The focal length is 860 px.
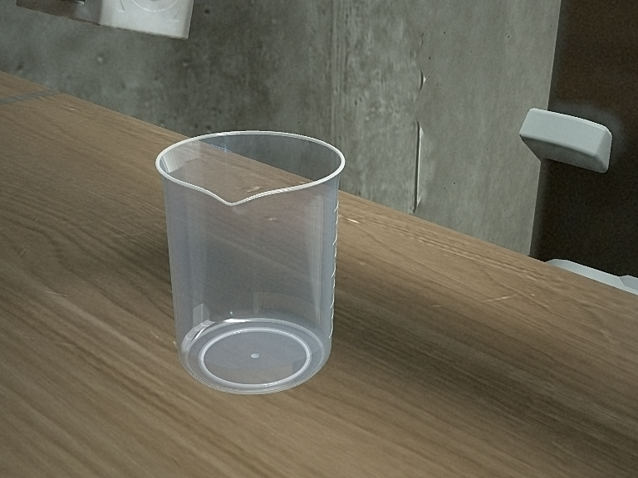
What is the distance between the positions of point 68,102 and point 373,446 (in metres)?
0.544

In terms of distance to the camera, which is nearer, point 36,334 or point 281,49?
point 36,334

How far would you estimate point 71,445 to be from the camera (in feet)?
1.073

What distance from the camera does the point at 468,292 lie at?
0.445 meters

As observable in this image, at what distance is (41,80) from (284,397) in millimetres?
796

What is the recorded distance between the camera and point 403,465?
317mm

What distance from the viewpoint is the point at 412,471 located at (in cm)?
31.4

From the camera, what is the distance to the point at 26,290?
0.441m

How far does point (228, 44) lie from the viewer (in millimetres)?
1234

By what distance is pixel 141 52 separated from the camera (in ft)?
3.712

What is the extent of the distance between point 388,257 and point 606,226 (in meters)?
0.299

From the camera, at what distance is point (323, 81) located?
140.1 centimetres

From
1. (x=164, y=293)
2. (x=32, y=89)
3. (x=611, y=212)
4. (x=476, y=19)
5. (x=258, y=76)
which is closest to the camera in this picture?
(x=164, y=293)

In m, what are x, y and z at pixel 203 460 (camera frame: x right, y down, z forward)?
(-0.043, 0.082, 0.319)

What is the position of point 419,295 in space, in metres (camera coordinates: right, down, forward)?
(0.052, 0.029, 0.441)

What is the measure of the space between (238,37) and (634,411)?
99.6 centimetres

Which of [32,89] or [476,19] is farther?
[476,19]
